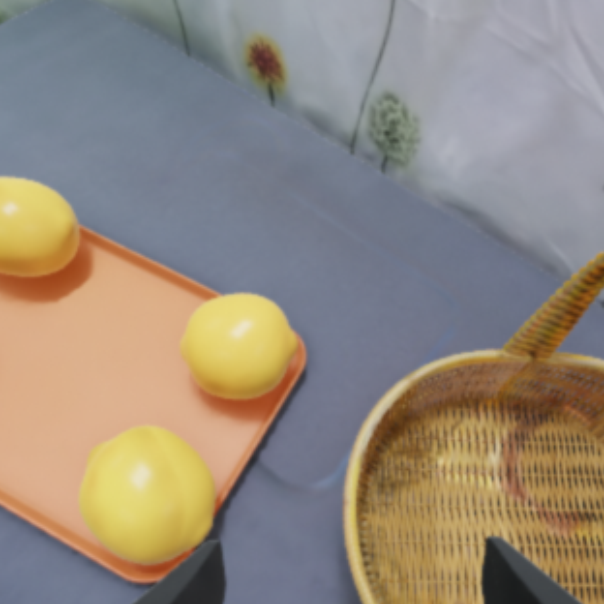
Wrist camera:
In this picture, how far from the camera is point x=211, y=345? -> 33.4 centimetres
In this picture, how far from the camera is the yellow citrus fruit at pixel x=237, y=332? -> 33.3 centimetres
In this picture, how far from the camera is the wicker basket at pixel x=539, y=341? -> 30.7 centimetres
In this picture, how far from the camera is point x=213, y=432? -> 37.3 centimetres
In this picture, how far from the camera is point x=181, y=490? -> 28.9 centimetres
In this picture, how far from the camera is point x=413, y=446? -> 36.1 centimetres
